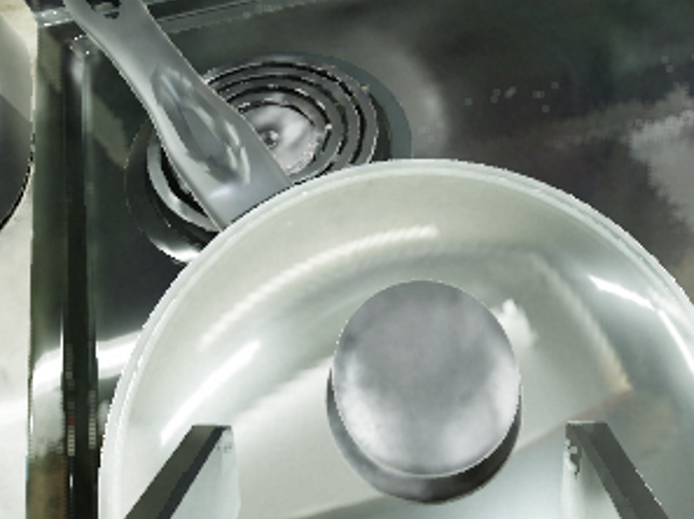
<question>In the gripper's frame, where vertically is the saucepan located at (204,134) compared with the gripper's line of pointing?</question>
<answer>6.4 centimetres up</answer>
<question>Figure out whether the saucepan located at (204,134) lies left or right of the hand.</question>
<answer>left</answer>
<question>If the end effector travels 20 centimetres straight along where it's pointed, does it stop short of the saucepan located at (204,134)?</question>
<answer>no</answer>
